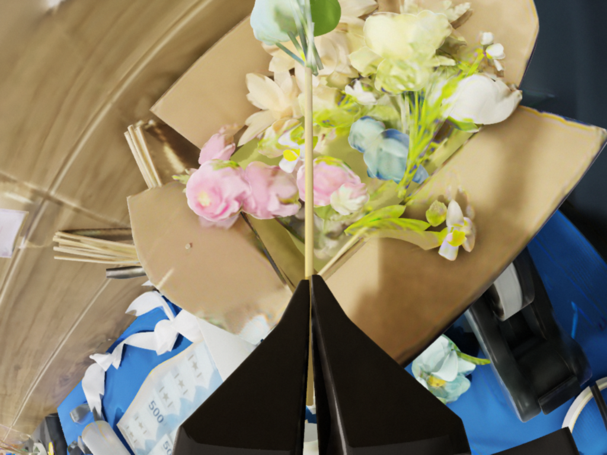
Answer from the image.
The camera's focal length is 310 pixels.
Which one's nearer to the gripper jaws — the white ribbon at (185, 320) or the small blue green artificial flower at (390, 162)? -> The small blue green artificial flower.
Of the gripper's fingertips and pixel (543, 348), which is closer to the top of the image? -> The gripper's fingertips.
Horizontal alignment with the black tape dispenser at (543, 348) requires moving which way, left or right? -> Right.
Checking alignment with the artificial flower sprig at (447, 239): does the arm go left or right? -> Right.
